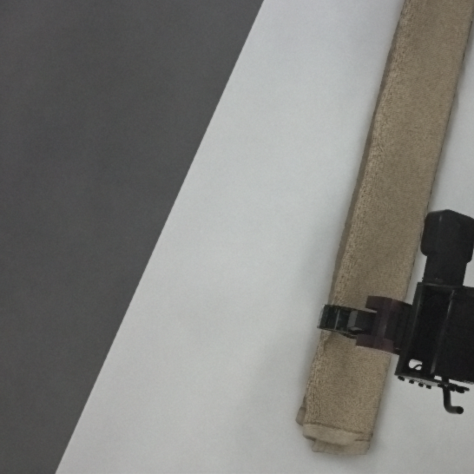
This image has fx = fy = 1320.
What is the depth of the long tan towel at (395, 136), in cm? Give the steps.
Physical size: about 9.0 cm
Opposite edges: (369, 130), (442, 148)
Size in pixels = sqrt((442 - 369)^2 + (148 - 130)^2) = 75 px
Depth = focal length * physical size / size in pixels = 1320 * 9.0 / 75 = 158.4 cm
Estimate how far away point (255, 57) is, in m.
1.60
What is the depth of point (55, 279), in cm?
237.8
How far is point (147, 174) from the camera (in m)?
2.40
